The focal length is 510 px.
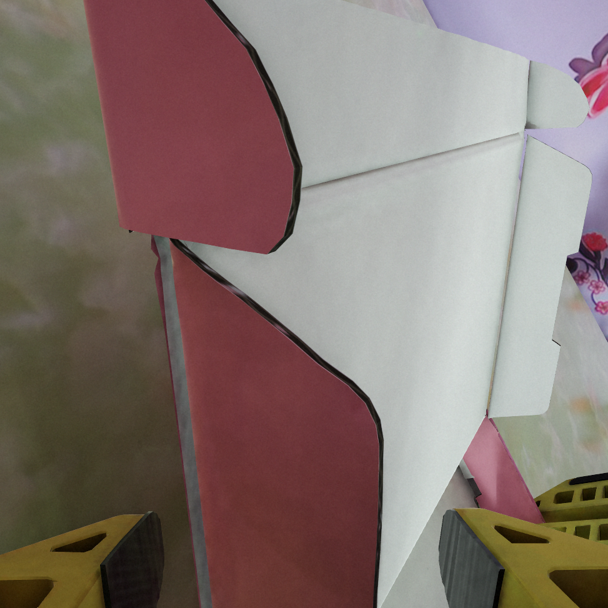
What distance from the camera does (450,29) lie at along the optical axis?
2.139 ft

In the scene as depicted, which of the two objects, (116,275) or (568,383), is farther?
(568,383)

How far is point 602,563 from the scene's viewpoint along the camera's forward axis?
6.6cm

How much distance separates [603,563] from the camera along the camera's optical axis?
6.6cm

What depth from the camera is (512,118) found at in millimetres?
180

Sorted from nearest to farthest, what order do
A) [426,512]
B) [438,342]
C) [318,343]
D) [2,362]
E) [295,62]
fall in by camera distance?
[295,62]
[318,343]
[2,362]
[438,342]
[426,512]

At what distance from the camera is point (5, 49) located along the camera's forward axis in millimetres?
164

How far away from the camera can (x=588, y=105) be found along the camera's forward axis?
0.625 ft

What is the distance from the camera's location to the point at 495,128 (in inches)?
6.43

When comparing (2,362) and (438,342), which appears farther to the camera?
(438,342)

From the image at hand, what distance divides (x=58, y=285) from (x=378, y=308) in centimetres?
9.7

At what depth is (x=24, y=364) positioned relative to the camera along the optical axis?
13.5 cm

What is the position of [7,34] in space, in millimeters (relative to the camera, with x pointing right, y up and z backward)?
(-97, 88, -167)

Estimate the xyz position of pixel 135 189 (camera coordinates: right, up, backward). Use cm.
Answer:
(-1.6, 1.1, -4.7)

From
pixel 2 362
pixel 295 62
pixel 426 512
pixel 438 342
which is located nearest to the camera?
pixel 295 62

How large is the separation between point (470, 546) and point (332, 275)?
0.154 feet

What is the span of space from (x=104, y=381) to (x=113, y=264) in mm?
39

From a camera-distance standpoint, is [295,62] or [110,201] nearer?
[295,62]

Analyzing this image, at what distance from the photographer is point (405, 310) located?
4.87 inches

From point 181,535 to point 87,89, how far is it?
0.505 feet

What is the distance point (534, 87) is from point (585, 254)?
574mm

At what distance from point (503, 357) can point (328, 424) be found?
204 mm

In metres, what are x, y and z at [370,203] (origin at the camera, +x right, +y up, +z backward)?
(0.013, 0.019, -0.097)
